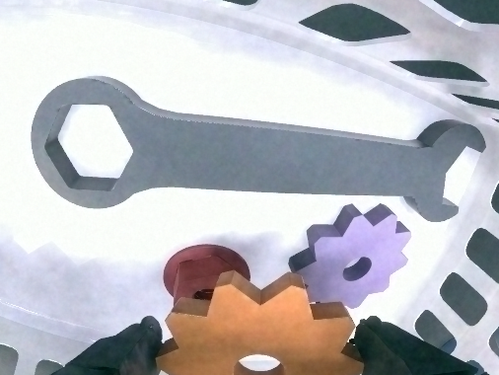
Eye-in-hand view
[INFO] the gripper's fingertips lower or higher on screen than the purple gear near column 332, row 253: lower
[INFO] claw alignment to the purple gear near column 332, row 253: right: 1.0 in, up: 0.4 in
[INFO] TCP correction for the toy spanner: left: 0.7 in, up: 2.1 in
